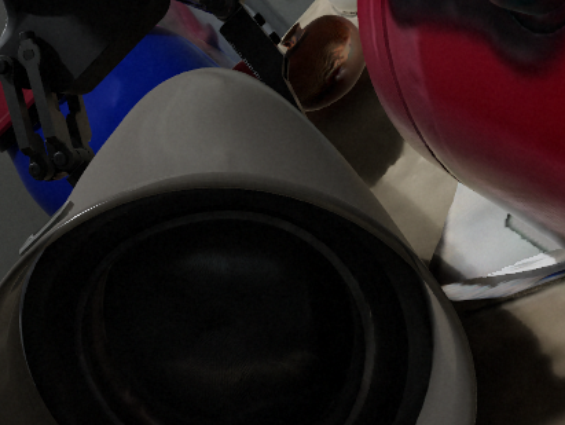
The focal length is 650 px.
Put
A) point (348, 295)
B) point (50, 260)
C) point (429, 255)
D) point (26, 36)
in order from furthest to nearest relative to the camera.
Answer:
1. point (26, 36)
2. point (429, 255)
3. point (348, 295)
4. point (50, 260)

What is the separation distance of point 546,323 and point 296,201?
79 millimetres

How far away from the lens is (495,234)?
198 mm

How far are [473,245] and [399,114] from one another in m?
0.052

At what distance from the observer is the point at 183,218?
143mm

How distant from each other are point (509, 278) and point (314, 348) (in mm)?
60

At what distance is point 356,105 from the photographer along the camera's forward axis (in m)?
0.352

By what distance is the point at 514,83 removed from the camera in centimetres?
11.3

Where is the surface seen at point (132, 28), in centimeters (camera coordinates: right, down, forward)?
(-6.3, -7.7, 27.6)

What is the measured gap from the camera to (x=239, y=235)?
16.3cm

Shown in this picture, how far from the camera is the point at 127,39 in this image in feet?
0.921

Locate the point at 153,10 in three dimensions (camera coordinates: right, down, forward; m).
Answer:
(-0.055, -0.084, 0.276)

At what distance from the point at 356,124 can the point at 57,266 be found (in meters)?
0.221

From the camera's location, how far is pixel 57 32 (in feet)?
0.903

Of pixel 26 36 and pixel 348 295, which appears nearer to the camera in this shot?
pixel 348 295

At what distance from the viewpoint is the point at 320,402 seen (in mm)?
176

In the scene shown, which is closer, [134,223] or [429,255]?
[134,223]

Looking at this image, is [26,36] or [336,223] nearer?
[336,223]

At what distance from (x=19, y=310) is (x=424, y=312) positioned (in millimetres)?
92

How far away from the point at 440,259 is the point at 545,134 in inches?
3.76

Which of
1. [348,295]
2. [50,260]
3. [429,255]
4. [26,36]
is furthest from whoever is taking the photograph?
[26,36]

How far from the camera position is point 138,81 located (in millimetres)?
1465

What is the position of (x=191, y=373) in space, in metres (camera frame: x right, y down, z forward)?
(-0.025, 0.044, 0.174)
